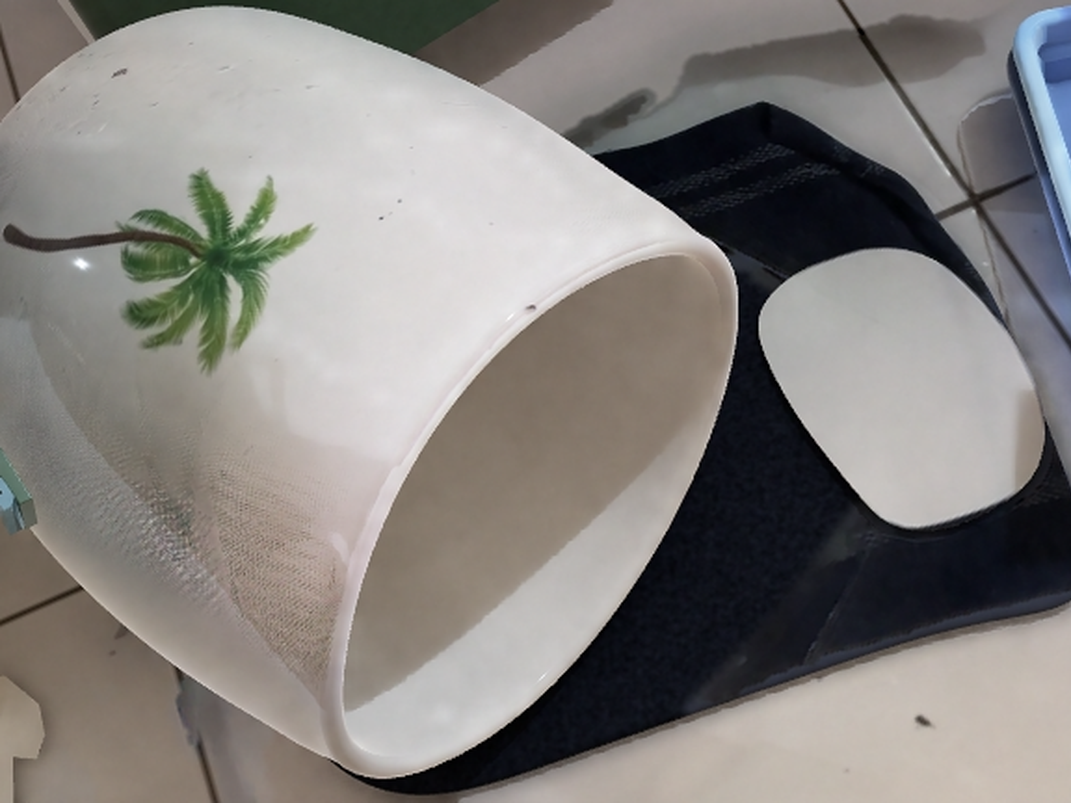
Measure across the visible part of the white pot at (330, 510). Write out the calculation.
True size ≈ 21.4 cm
Opposite edges: (137, 635), (484, 91)
Apparent size = √((484 − 137)² + (635 − 91)²) = 645 px
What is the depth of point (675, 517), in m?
0.64
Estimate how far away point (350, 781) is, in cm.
60.8
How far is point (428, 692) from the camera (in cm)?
58.1
